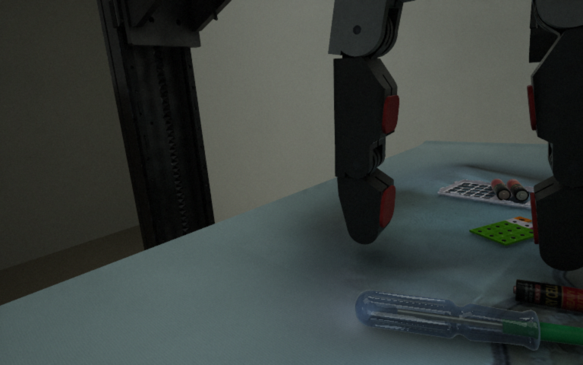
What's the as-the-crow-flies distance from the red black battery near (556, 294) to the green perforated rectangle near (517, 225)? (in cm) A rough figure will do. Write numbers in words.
Fourteen centimetres
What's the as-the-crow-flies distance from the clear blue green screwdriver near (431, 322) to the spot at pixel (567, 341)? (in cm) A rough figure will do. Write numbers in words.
Six centimetres
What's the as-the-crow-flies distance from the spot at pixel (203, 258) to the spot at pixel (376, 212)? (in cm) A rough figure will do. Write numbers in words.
Sixteen centimetres
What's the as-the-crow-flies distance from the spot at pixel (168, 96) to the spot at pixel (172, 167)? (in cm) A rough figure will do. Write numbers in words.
Fourteen centimetres
